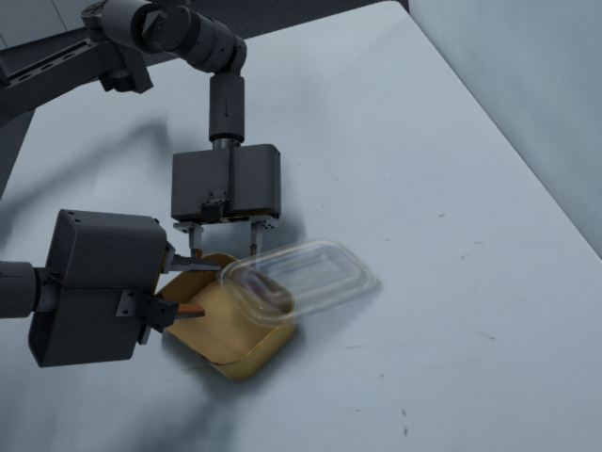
1. Point (588,262) is how far from the camera (inches)?
26.7 inches or so.
2. How far is point (357,210) from where the picture was taken (inches)?
Close to 32.6 inches.
3. depth of the clear takeout box lid at pixel (309,278)
I need it in inches.
Estimated at 27.7 inches.
